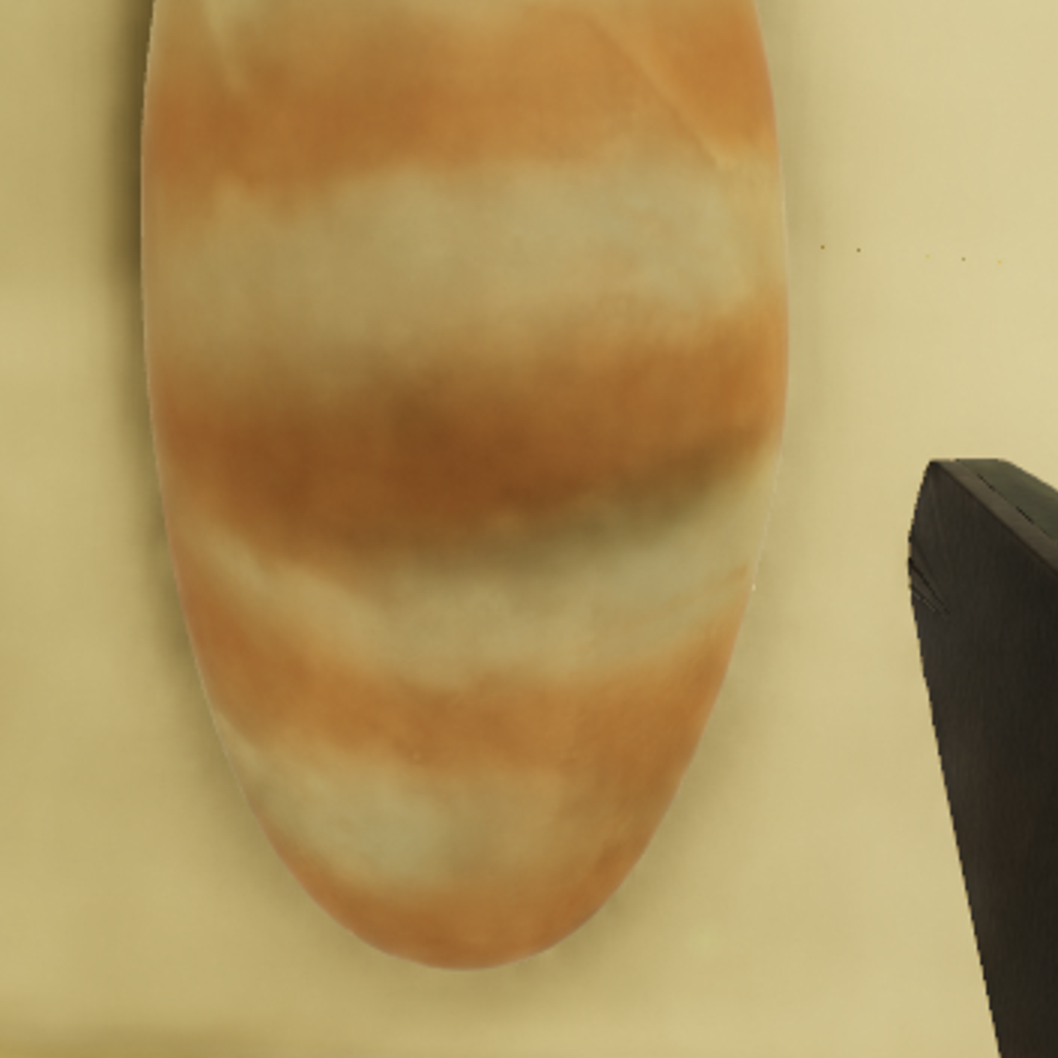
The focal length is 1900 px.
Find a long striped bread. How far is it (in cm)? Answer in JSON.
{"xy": [531, 376], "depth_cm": 16.3}
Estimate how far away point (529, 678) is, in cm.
17.7
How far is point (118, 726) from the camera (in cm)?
21.3
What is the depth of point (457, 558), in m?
0.169
